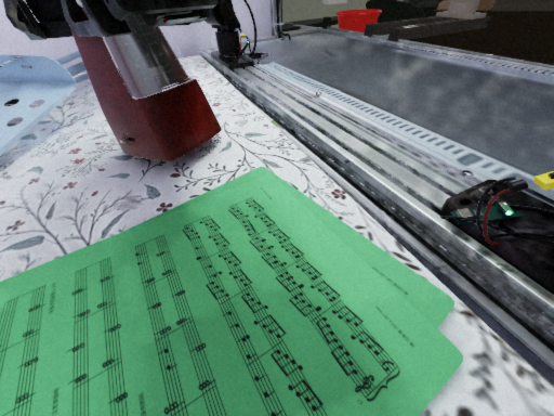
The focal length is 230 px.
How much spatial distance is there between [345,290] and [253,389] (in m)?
0.078

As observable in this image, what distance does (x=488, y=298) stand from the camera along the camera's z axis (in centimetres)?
16.9

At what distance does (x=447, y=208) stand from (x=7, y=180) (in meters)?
0.480

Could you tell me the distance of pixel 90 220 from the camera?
0.222m

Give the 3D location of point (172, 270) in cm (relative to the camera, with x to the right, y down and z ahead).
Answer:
(-7.8, 4.7, 17.4)

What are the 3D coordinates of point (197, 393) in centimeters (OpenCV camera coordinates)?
(-4.1, 9.6, 12.0)

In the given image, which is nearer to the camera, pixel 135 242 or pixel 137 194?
pixel 135 242

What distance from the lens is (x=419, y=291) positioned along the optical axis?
0.152m

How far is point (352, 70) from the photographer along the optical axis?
525 millimetres

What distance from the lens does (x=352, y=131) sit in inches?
12.74

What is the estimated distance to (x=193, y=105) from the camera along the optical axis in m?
0.266

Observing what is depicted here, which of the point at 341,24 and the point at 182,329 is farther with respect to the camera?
the point at 341,24

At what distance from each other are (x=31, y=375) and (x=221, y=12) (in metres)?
0.712

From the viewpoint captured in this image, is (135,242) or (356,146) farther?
(356,146)

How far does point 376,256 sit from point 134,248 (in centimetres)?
19.2

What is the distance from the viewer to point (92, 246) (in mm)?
195

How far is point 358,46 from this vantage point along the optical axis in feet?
2.291
